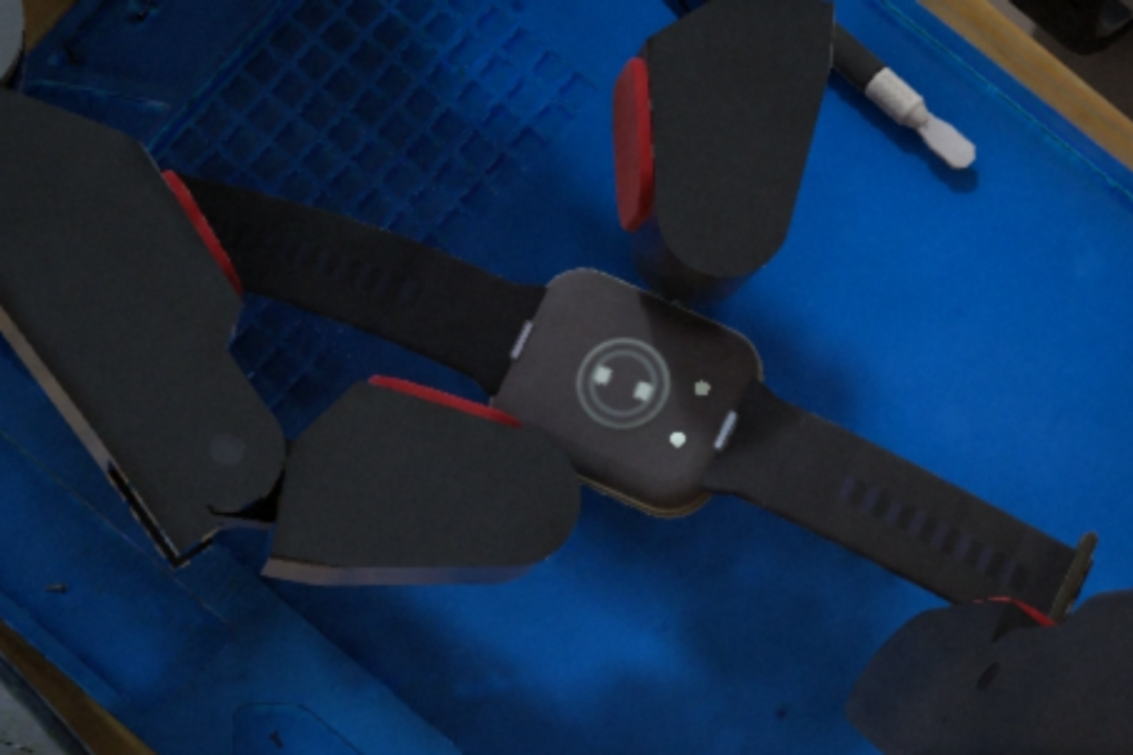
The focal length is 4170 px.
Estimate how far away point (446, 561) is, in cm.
75.8
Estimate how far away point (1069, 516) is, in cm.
86.3
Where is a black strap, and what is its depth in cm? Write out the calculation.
Location: (391, 271)
Edges: (330, 319), (365, 222)
Apparent size = sqrt((365 - 330)**2 + (319 - 222)**2) = 103 px
Physical size ~ 2.0 cm
Depth = focal length * physical size / apparent size = 4170 * 2.0 / 103 = 81.0 cm
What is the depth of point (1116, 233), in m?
0.879
